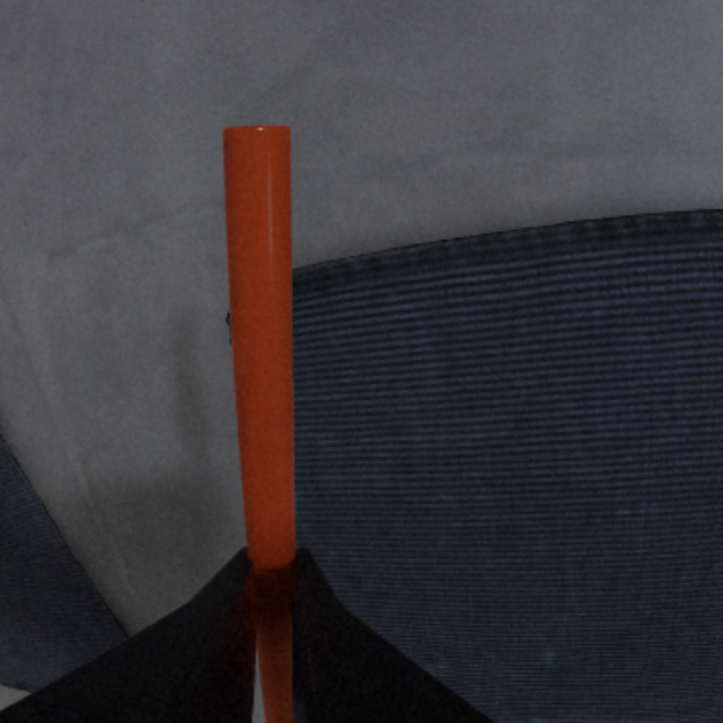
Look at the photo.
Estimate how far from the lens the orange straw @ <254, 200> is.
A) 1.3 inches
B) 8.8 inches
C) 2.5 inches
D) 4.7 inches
C
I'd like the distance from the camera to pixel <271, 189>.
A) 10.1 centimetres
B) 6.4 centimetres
B
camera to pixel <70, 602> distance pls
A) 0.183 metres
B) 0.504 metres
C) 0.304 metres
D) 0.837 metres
C
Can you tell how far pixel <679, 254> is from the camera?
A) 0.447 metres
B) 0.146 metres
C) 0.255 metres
B
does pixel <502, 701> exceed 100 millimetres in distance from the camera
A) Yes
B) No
A
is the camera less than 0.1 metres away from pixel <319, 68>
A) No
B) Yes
A
